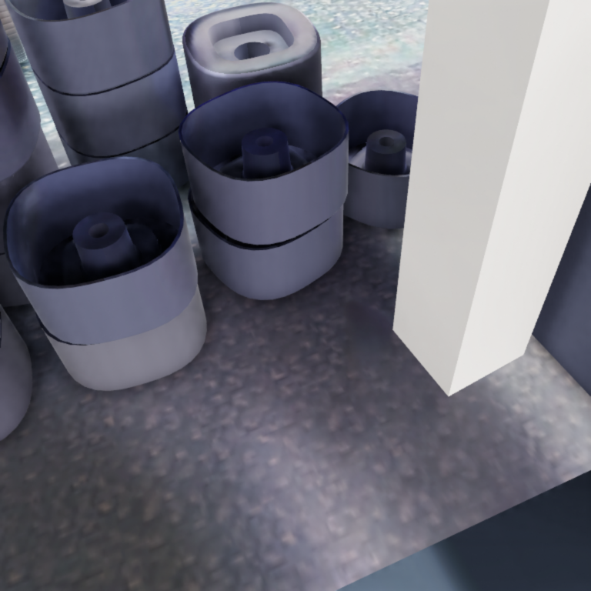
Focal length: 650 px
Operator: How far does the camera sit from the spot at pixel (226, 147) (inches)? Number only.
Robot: 15.0
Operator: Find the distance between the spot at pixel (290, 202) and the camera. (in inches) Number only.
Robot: 12.7
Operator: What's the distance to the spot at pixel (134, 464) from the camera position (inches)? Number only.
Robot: 12.4
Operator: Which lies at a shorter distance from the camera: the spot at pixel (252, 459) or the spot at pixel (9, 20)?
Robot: spot at pixel (252, 459)
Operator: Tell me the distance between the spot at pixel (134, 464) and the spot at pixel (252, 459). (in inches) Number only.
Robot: 2.2
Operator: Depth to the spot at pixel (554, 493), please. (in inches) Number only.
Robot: 11.8
